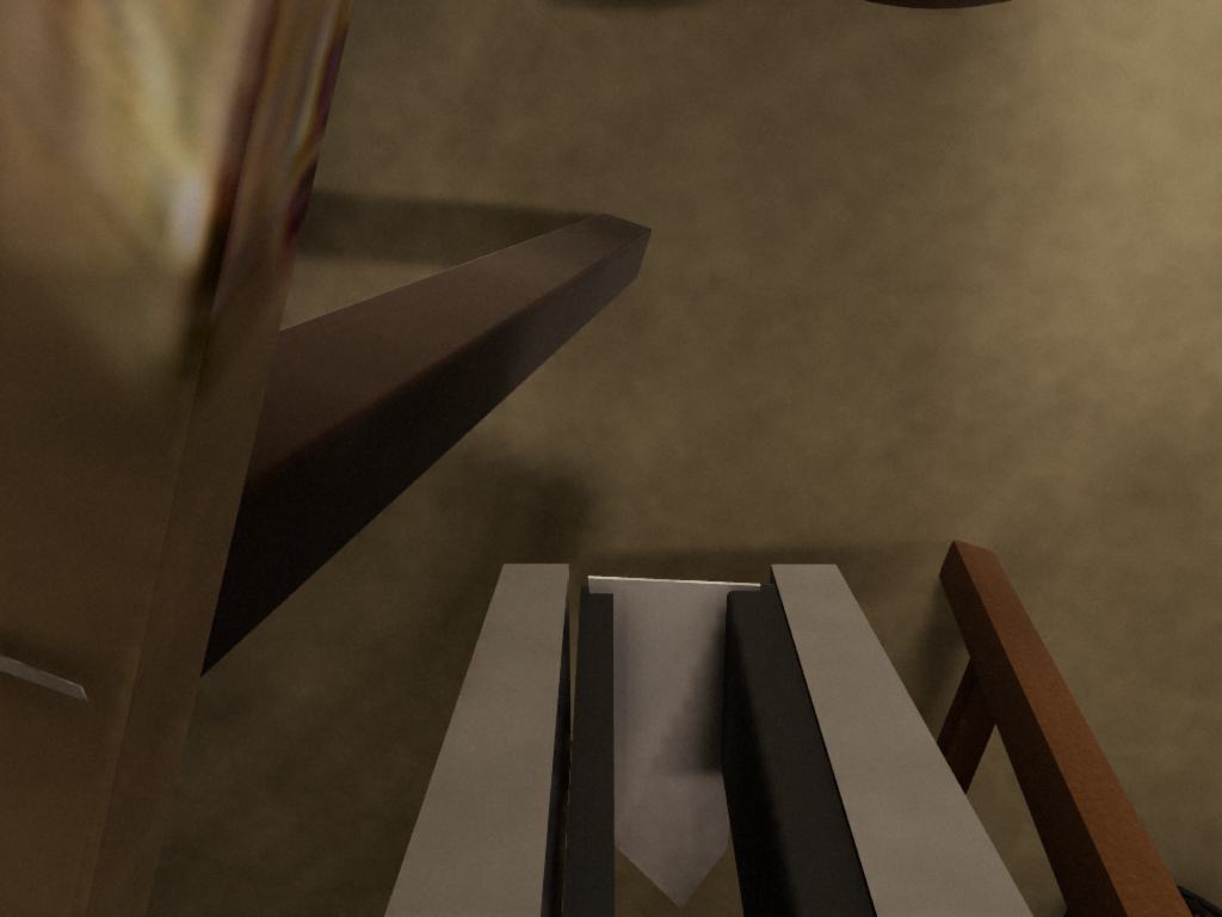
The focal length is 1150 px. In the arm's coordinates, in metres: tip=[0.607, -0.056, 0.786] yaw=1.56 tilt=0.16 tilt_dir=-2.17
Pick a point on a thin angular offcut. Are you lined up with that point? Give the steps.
Thin angular offcut: at (26, 672)
Going straight down, the gripper lands at: (765, 195)
Offset right in the picture ≈ -0.057 m
Offset up in the picture ≈ -0.012 m
Picture right, in the arm's axes = (cos(yaw), sin(yaw)) = (cos(1.56), sin(1.56)) = (0.011, 1.000)
Picture up, in the arm's axes = (-sin(yaw), cos(yaw)) = (-1.000, 0.011)
Move = offset right × picture right + offset up × picture up = -0.057 × (0.011, 1.000) + (-0.012) × (-1.000, 0.011) = (0.011, -0.057) m
Target = tip + move = (0.607, -0.056) + (0.011, -0.057) = (0.618, -0.113) m
Distance to move = √(0.011² + (-0.057)²) = 0.058 m
Lined up (within 0.02 m)? 0.058 ≥ 0.02, so no
